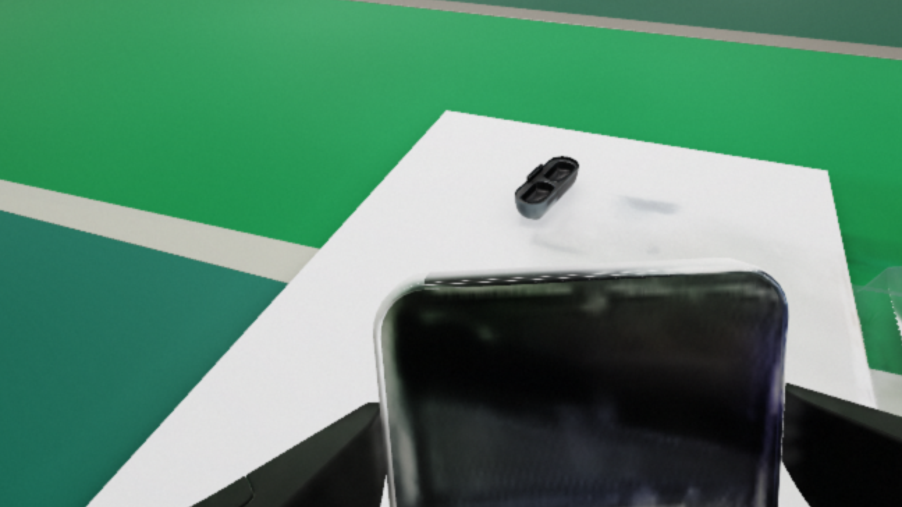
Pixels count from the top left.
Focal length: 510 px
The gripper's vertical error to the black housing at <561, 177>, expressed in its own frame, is 3 cm up.
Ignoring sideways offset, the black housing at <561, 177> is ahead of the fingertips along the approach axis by 28 cm.
